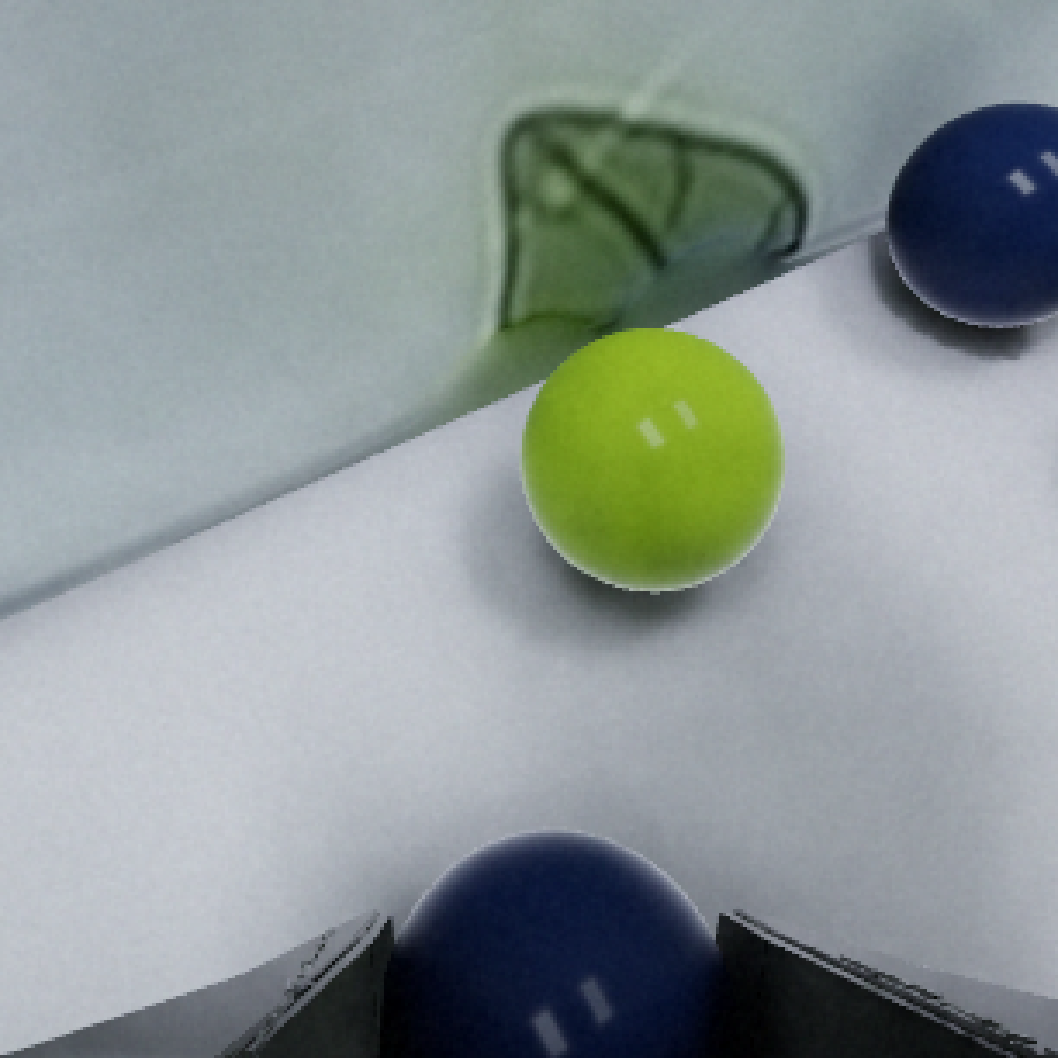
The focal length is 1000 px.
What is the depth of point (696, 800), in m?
0.12
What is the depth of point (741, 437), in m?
0.12
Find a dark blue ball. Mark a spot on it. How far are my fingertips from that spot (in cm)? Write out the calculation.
Where the fingertips would meet: at (553, 896), depth ≈ 10.2 cm
Dark blue ball: at (586, 959), depth ≈ 8.4 cm
Forward = object depth - fingertip depth = 8.4 - 10.2 = -1.8 cm
Right of the fingertips ≈ 0.2 cm
Down from the fingertips ≈ -0.4 cm
Distance = √(forward² + right² + down²) = √((-1.8)² + 0.2² + (-0.4)²) = 1.9 cm
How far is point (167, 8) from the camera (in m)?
0.09
